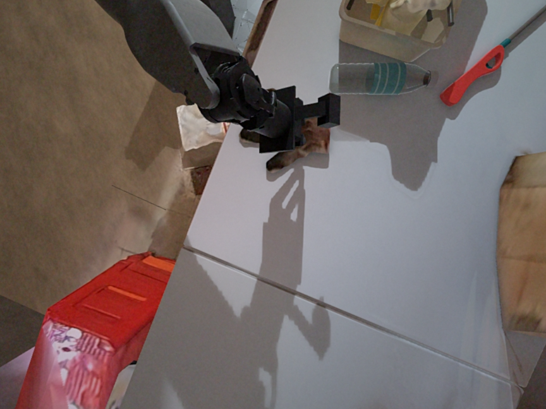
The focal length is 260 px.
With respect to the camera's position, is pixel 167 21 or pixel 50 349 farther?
pixel 50 349

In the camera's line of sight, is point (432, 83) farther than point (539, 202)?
Yes

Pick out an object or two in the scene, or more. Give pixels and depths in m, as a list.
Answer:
- clear water bottle (386, 75): 0.495 m
- red long lighter (457, 87): 0.532 m

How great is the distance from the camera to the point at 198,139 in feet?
4.011

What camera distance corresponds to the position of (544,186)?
44.2 cm

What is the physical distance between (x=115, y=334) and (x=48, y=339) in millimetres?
169

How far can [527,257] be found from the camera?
47.0 cm

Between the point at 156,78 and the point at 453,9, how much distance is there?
1.613ft

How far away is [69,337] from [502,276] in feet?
3.507

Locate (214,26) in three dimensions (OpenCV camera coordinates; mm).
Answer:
(-75, -224, 325)

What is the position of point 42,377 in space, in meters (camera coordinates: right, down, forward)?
(-0.635, 0.474, 0.699)

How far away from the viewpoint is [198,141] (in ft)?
4.017

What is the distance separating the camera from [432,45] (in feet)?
1.510

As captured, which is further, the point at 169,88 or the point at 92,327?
the point at 92,327

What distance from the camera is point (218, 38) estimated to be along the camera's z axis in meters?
0.320

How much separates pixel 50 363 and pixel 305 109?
90.2cm

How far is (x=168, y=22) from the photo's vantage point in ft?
0.930

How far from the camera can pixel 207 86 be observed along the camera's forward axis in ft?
0.933
